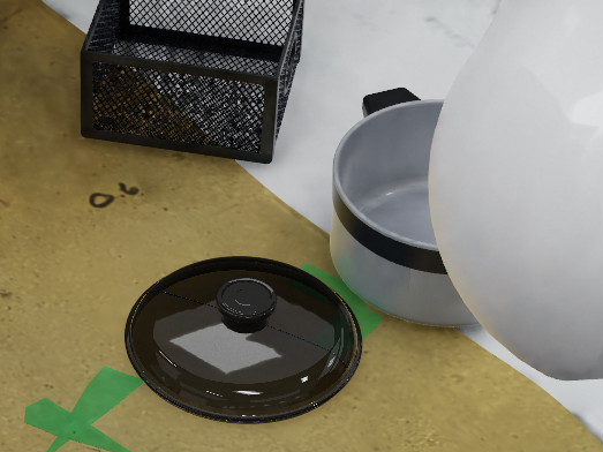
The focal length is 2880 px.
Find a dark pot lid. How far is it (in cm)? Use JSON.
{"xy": [295, 333], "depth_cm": 148.3}
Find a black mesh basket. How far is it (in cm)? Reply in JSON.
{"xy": [120, 25], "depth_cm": 169.3}
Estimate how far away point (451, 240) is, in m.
0.78
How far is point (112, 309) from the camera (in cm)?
151.5
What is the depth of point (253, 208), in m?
1.59
